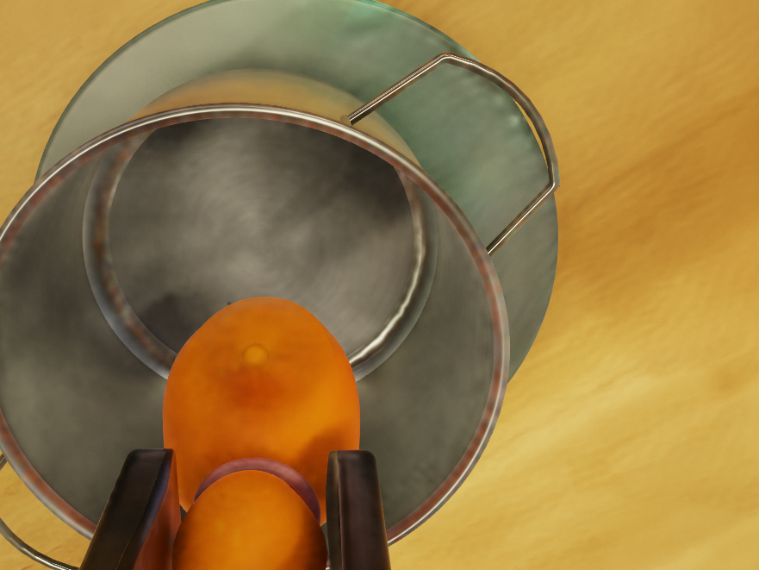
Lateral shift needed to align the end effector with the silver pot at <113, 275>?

I'd say 4.3 centimetres left.

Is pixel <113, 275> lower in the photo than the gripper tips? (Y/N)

N.

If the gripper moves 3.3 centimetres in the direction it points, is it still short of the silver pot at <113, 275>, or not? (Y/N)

Y.

